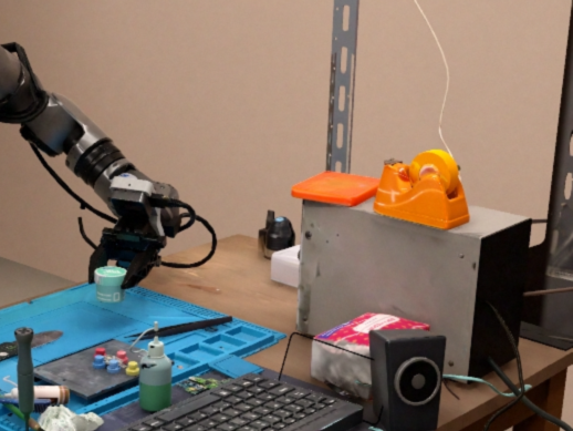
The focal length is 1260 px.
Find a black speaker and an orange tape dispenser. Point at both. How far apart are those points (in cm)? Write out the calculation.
Black speaker: at (397, 372), depth ≈ 120.8 cm
Orange tape dispenser: at (423, 184), depth ≈ 131.9 cm
Offset in the image plane ≈ 19.2 cm
Depth offset = 131.9 − 120.8 = 11.1 cm
Distance = √(offset in the image plane² + depth offset²) = √(19.2² + 11.1²) = 22.2 cm
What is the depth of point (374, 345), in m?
1.24
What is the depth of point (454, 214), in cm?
131.3
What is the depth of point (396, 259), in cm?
135.9
